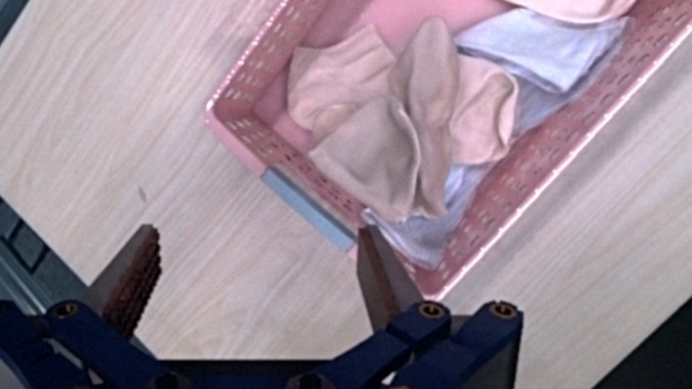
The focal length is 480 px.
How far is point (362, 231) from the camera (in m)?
0.178
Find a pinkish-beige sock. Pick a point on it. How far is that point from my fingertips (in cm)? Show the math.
Where the fingertips would meet: at (260, 236), depth ≈ 19.7 cm
Pinkish-beige sock: at (341, 133), depth ≈ 34.4 cm
Forward = object depth - fingertip depth = 34.4 - 19.7 = 14.7 cm
Right of the fingertips ≈ 5.2 cm
Down from the fingertips ≈ -4.0 cm
Straight-line distance = √(forward² + right² + down²) = √(14.7² + 5.2² + (-4.0)²) = 16.1 cm
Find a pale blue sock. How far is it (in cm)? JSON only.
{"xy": [523, 40], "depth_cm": 34.7}
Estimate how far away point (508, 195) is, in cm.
32.1
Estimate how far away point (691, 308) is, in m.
0.546
